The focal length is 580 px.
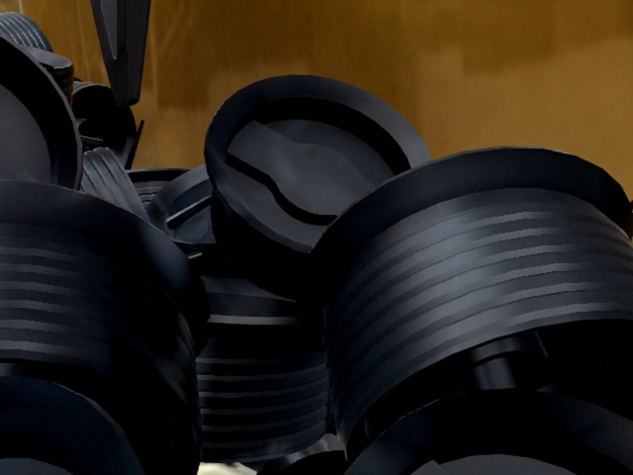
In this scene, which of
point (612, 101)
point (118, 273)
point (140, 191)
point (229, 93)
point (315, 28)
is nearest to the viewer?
point (118, 273)

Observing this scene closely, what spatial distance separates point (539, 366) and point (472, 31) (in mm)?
226

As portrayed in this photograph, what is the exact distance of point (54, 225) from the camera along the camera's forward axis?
10.1cm

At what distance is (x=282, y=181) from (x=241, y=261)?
0.095 feet

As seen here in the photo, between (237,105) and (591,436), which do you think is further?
(237,105)

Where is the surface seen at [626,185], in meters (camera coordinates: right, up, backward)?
(0.147, 0.025, -0.275)

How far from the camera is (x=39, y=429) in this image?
77mm

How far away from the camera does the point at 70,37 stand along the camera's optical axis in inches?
17.86

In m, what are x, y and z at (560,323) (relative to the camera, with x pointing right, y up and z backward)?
(0.036, -0.012, -0.084)

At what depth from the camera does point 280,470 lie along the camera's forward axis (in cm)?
20.5

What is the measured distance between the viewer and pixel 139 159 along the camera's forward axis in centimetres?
44.3

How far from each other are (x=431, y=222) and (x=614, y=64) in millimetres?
216

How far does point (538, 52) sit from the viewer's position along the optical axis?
283 mm

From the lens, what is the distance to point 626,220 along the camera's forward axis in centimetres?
12.0

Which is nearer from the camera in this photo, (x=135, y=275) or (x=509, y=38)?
(x=135, y=275)

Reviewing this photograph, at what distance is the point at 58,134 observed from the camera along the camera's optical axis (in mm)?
150

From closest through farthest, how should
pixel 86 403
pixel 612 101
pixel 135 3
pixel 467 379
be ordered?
pixel 86 403 → pixel 467 379 → pixel 135 3 → pixel 612 101

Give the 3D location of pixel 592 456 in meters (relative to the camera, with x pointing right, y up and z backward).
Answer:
(0.051, -0.041, -0.107)

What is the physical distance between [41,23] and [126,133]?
144mm

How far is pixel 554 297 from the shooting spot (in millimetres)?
86

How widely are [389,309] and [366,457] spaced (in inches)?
1.04

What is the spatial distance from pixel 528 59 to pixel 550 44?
0.039 feet

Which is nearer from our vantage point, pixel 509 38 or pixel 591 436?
pixel 591 436
